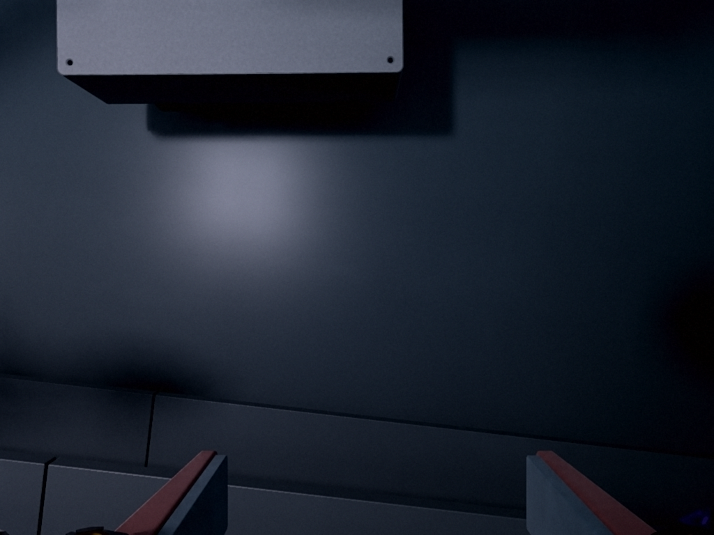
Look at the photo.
Q1. How far away from the viewer does pixel (433, 36) sit? A rough figure will do.
A1. Around 1.5 m

Q2. Compute the depth of pixel (160, 466) in camera coordinates. A rough figure will do.
A2. Around 1.4 m

Q3. How far is pixel (159, 474) away from pixel (588, 166)? A rough figure will do.
A3. Around 1.1 m

Q4. Checking: how far is pixel (351, 168) from pixel (72, 11)? A rough figure will do.
A4. Around 0.6 m

Q5. How long would a straight line from pixel (433, 36) to pixel (160, 466) be? A rough figure will do.
A5. Around 1.1 m

